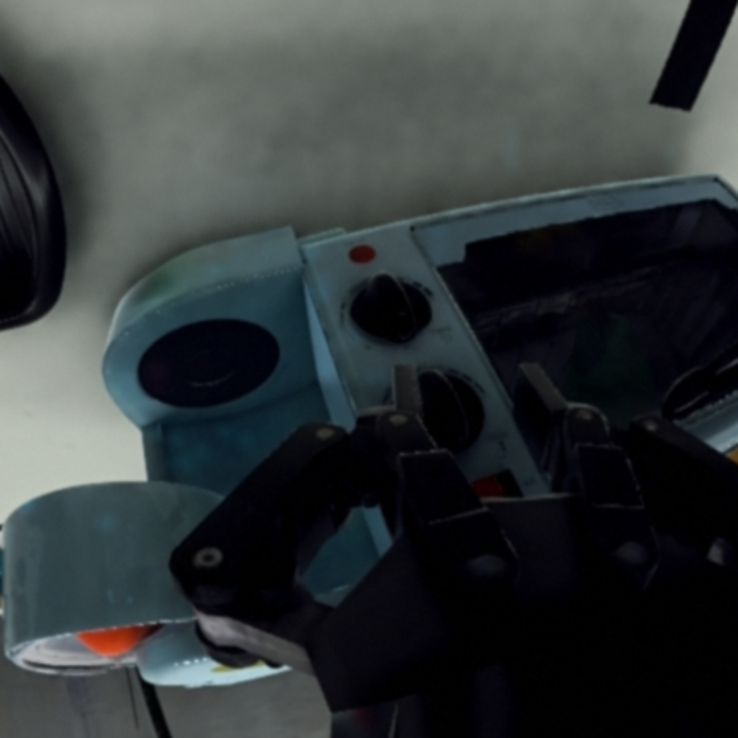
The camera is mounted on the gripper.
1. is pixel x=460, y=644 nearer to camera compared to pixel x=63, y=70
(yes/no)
Yes
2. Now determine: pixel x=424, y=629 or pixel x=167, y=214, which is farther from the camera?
My answer is pixel x=167, y=214.
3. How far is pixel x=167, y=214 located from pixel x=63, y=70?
About 96 millimetres.
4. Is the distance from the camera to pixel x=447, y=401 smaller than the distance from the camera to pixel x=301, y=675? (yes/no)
Yes
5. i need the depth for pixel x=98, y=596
Somewhere near 136 millimetres.
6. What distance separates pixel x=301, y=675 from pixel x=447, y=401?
1018 millimetres or so.
